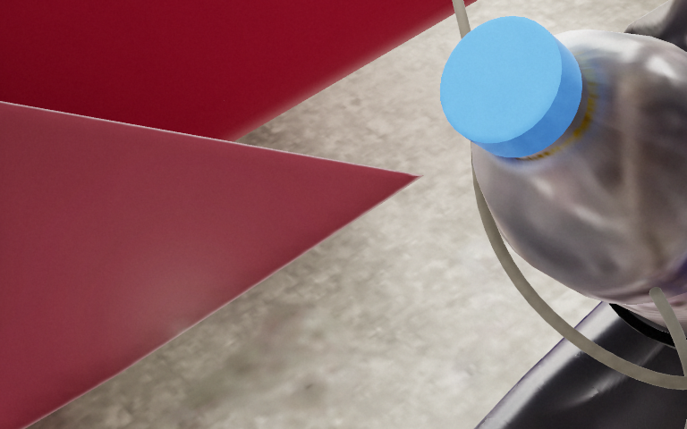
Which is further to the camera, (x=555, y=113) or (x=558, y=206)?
(x=558, y=206)

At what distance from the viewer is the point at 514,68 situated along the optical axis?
264mm

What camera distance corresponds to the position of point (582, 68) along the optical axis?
0.279 metres

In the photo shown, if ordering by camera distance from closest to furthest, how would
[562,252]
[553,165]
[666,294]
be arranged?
1. [553,165]
2. [562,252]
3. [666,294]

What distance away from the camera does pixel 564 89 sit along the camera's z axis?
26.0 centimetres

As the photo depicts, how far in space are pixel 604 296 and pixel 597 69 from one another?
7.4cm

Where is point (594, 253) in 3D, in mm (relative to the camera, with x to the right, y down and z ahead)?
(65, 10, 297)

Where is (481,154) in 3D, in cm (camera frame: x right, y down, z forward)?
(3.6, -1.6, 30.0)

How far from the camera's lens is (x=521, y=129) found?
0.259 metres

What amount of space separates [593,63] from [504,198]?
41 millimetres

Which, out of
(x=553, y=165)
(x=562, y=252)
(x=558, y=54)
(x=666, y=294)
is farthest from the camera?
(x=666, y=294)

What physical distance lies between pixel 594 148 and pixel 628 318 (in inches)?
5.41

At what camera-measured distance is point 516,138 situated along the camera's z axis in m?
0.261

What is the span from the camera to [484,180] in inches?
11.97

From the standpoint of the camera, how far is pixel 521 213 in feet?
0.970

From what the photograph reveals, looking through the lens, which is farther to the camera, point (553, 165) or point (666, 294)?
point (666, 294)

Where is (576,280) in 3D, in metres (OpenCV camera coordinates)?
(0.063, 0.018, 0.312)

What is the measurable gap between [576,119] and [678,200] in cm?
3.9

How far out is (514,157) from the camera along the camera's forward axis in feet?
0.922

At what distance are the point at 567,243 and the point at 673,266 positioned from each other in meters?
0.032

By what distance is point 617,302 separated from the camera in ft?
1.087
